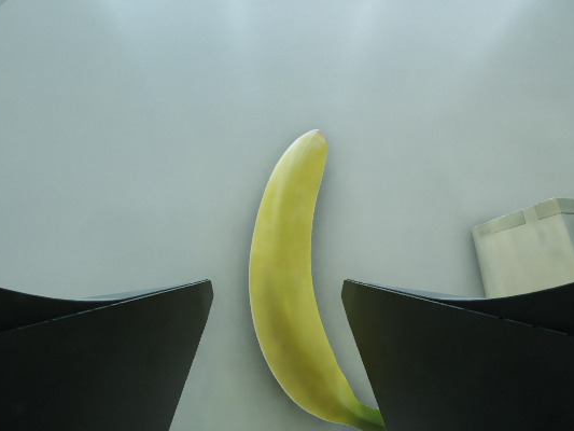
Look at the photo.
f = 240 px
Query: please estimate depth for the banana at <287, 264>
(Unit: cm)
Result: Depth: 12.2 cm.
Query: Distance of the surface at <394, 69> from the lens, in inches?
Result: Looks like 9.0 in.
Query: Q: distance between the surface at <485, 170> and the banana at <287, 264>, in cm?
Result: roughly 18.3 cm
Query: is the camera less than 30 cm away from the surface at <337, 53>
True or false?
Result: true
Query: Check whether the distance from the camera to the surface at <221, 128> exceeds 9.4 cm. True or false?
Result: true
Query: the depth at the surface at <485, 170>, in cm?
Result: 19.4 cm.
